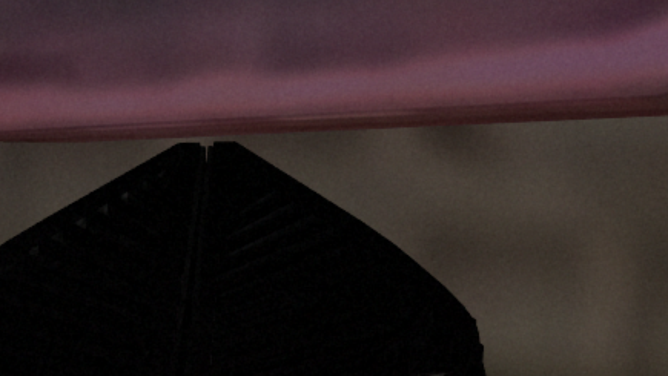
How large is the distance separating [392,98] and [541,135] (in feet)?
0.151

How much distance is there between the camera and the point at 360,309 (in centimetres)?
10.9

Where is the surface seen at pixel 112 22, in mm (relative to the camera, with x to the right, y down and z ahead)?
(-24, -18, 131)

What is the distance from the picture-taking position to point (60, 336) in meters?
0.103

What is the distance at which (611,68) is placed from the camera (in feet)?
0.362

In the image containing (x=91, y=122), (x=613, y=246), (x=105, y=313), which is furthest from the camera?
(x=613, y=246)

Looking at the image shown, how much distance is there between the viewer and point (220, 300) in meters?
0.111

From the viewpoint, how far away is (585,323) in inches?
6.31

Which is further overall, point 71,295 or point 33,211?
point 33,211

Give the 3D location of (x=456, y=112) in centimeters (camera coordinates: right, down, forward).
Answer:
(1.2, -0.8, 12.2)

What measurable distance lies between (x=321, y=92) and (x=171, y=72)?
18 millimetres

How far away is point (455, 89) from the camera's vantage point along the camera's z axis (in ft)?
0.380

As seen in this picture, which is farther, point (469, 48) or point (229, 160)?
point (229, 160)

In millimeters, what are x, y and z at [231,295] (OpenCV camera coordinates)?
(-10, 10, 111)

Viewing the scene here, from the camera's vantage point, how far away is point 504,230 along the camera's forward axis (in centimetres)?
15.8

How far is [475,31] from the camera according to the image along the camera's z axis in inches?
4.53

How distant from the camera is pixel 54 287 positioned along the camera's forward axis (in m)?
0.110

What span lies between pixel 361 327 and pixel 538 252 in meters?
0.059

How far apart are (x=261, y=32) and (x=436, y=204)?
43 mm

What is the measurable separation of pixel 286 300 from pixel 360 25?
2.9 cm

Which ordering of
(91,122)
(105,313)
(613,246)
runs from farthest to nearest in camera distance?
(613,246), (91,122), (105,313)
